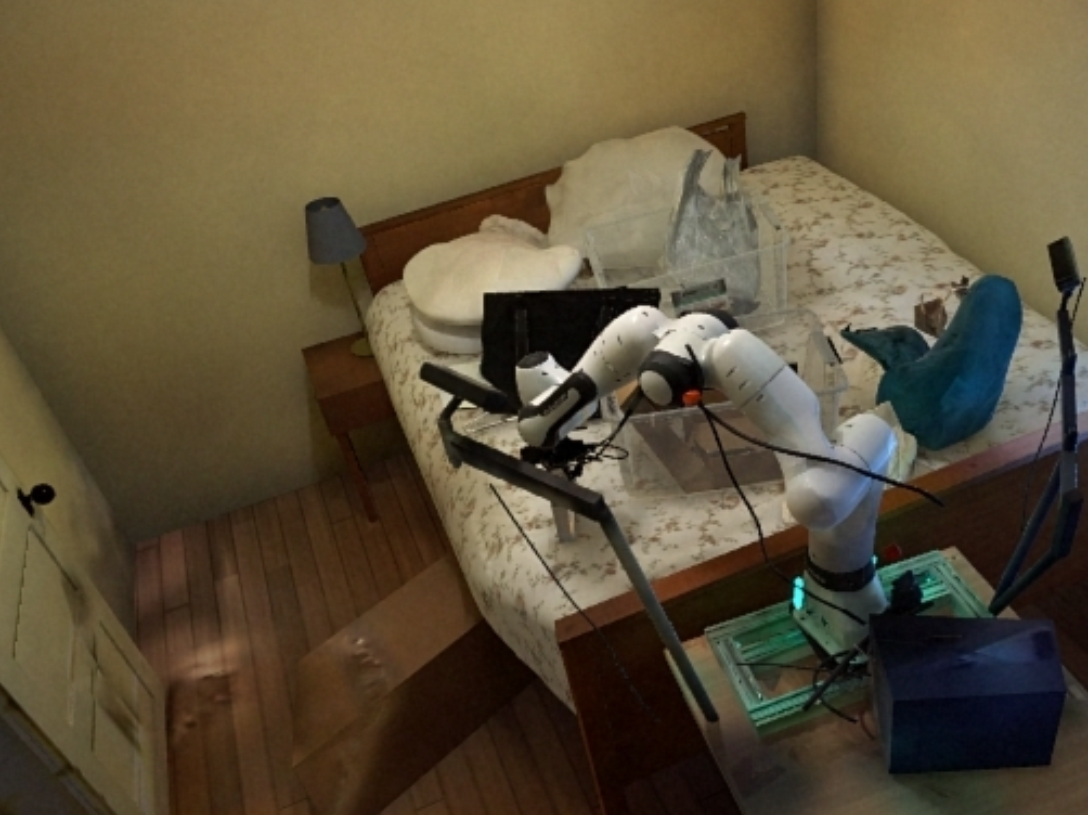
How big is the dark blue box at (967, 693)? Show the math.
True span ~ 32.8 cm
Edge pixels: (869, 693), (1066, 693)
Span in the image = 1066 - 869 = 197 px
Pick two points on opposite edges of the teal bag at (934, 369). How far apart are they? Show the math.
True span ~ 35.0 cm
Edge pixels: (875, 395), (1018, 334)
Span in the image = sqrt((1018 - 875)**2 + (395 - 334)**2) = 155 px
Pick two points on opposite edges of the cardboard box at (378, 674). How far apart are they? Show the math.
True span ~ 44.5 cm
Edge pixels: (344, 627), (440, 760)
Span in the image = sqrt((440 - 344)**2 + (760 - 627)**2) = 164 px
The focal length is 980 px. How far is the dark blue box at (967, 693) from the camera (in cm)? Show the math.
Depth = focal length * true span / span in the image = 980 * 32.8 / 197 = 163.2 cm
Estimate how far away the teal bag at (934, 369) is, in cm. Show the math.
Depth = focal length * true span / span in the image = 980 * 35.0 / 155 = 221.3 cm
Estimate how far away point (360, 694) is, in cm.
241.1
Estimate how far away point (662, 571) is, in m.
2.085
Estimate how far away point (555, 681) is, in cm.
225.7
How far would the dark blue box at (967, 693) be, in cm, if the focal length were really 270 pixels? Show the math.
Depth = focal length * true span / span in the image = 270 * 32.8 / 197 = 45.0 cm
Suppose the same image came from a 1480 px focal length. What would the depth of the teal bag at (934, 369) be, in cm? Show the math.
Depth = focal length * true span / span in the image = 1480 * 35.0 / 155 = 334.2 cm
